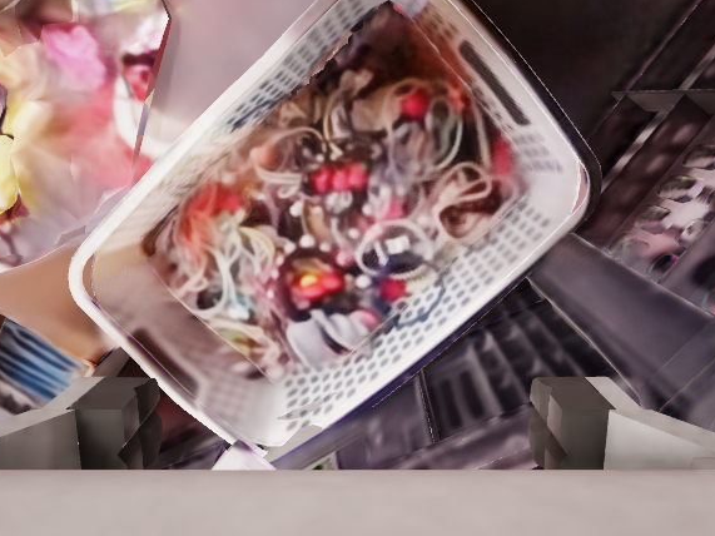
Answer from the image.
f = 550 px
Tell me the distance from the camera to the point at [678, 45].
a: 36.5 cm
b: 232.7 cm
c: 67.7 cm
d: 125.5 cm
a
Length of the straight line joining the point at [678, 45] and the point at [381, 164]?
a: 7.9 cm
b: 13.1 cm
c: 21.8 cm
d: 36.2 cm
c
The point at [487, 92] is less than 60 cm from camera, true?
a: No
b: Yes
b
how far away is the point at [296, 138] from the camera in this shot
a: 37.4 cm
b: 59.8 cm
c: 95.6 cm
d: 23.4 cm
a
